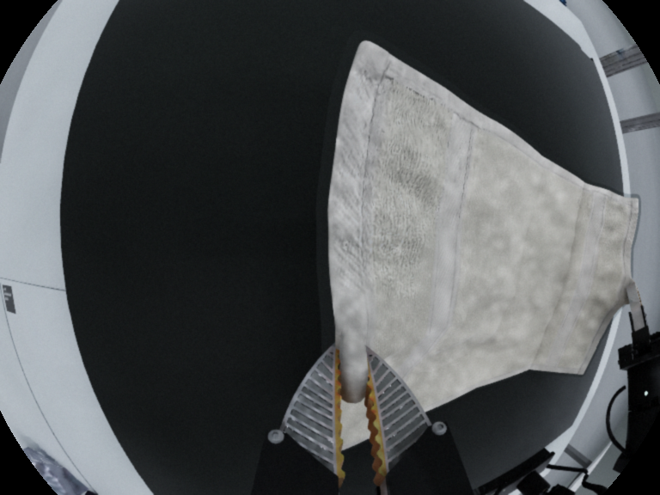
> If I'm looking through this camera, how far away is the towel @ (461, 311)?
That's 5.9 inches.
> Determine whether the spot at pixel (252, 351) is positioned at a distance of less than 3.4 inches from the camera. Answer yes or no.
no
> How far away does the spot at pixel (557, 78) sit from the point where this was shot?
The camera is 9.3 inches from the spot at pixel (557, 78).
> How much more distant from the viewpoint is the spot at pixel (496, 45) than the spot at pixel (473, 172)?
I'd say 3.4 inches.
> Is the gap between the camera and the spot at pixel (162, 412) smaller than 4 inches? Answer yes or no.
no
